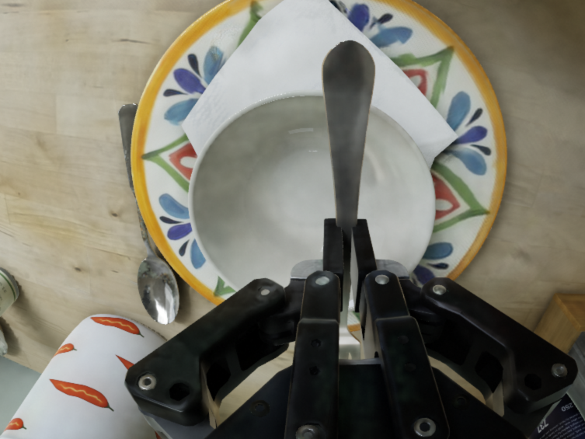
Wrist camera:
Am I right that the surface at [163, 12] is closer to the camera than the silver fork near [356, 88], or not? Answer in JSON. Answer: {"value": false}
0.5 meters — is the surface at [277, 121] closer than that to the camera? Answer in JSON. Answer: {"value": true}
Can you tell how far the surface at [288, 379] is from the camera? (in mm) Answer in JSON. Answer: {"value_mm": 93}
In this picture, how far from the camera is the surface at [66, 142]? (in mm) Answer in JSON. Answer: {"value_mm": 268}
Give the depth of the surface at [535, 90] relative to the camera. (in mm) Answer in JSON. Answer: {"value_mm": 223}
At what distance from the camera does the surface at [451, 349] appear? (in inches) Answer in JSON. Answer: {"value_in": 4.7}
